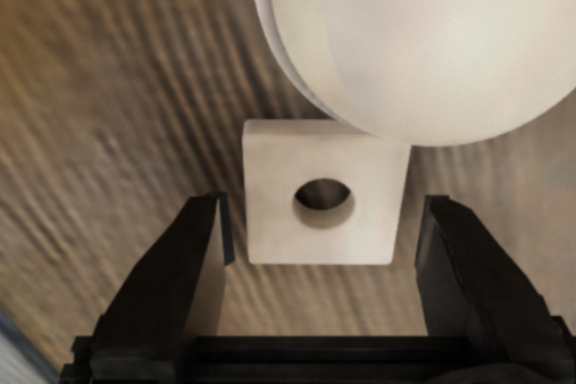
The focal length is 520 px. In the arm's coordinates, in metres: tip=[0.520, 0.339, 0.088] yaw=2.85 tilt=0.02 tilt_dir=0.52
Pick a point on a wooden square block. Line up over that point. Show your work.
Wooden square block: pixel (281, 216)
Going straight down, the gripper lands at: (318, 190)
Offset right in the image ~ -0.011 m
Offset up in the image ~ -0.002 m
Image right, in the arm's axes = (cos(yaw), sin(yaw)) = (cos(2.85), sin(2.85)) = (-0.958, 0.287)
Image up, in the arm's axes = (-sin(yaw), cos(yaw)) = (-0.287, -0.958)
Move = offset right * image right + offset up * image up = -0.011 * (-0.958, 0.287) + (-0.002) * (-0.287, -0.958) = (0.011, -0.001) m
New position = tip + move = (0.520, 0.339) + (0.011, -0.001) = (0.531, 0.338) m
Distance to move = sqrt(0.011**2 + (-0.001)**2) = 0.011 m
Lined up before moving (within 0.02 m)? 0.011 < 0.02, so yes
